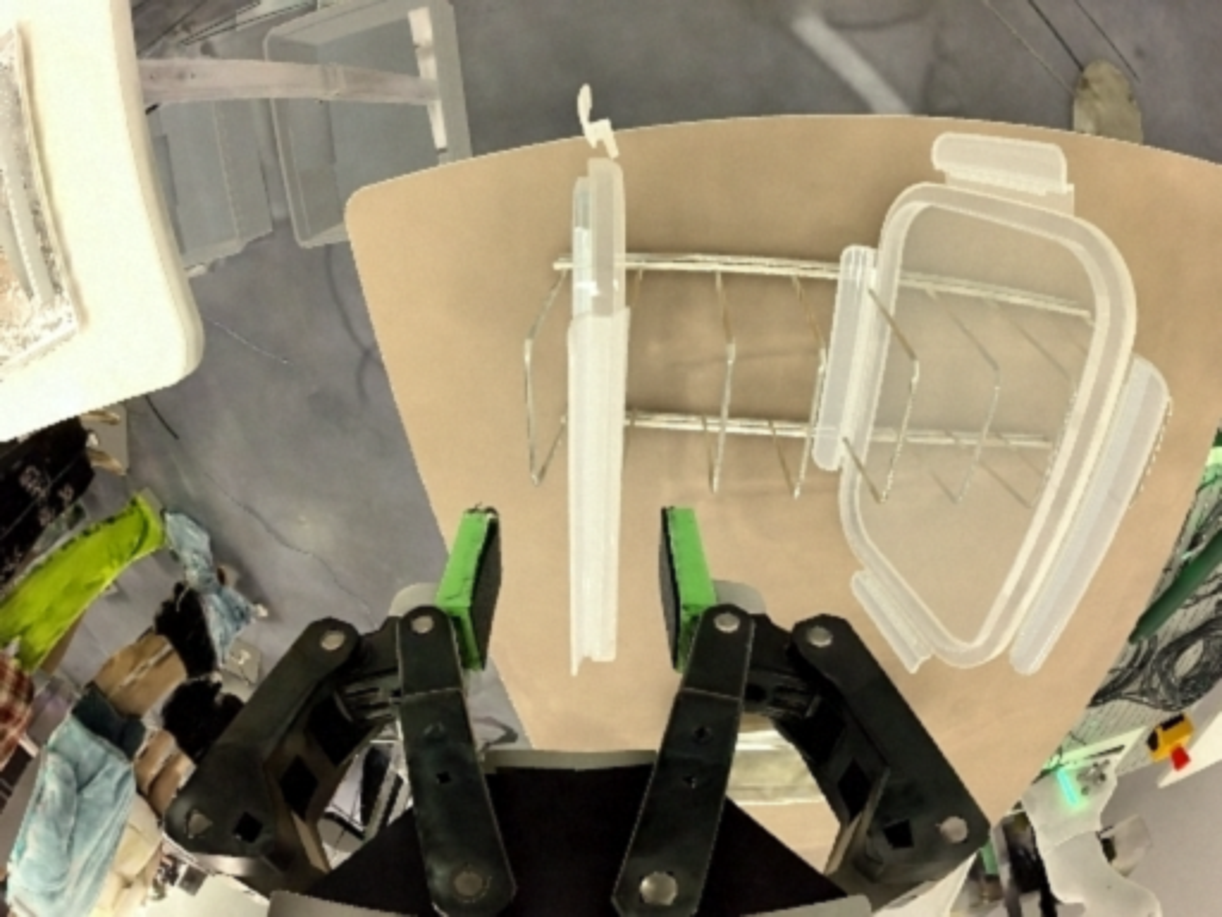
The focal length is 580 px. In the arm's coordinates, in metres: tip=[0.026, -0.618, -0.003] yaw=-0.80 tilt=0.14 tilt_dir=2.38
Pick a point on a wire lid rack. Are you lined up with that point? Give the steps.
Wire lid rack: pixel (793, 268)
Where the gripper would land: (585, 515)
Offset right in the picture ≈ 0.079 m
Offset up in the picture ≈ 0.045 m
Picture right, in the arm's axes = (cos(yaw), sin(yaw)) = (cos(-0.80), sin(-0.80)) = (0.697, -0.717)
Picture up, in the arm's axes = (-sin(yaw), cos(yaw)) = (0.717, 0.697)
Move = offset right · picture right + offset up · picture up = 0.079 · (0.697, -0.717) + 0.045 · (0.717, 0.697) = (0.087, -0.025) m
Goal = tip + move = (0.026, -0.618) + (0.087, -0.025) = (0.113, -0.643) m
Length of the move = √(0.087² + (-0.025)²) = 0.091 m
Lined up (within 0.02 m)? 0.091 ≥ 0.02, so no
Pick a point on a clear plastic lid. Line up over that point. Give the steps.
Clear plastic lid: pixel (590, 447)
Where the gripper would land: (585, 515)
Offset right in the picture ≈ 0.002 m
Offset up in the picture ≈ 0.022 m
Picture right, in the arm's axes = (cos(yaw), sin(yaw)) = (cos(-0.80), sin(-0.80)) = (0.697, -0.717)
Picture up, in the arm's axes = (-sin(yaw), cos(yaw)) = (0.717, 0.697)
Move = offset right · picture right + offset up · picture up = 0.002 · (0.697, -0.717) + 0.022 · (0.717, 0.697) = (0.017, 0.014) m
Goal = tip + move = (0.026, -0.618) + (0.017, 0.014) = (0.043, -0.604) m
Length of the move = √(0.017² + 0.014²) = 0.022 m
Already lined up (within 0.02 m)? 0.022 ≥ 0.02, so no
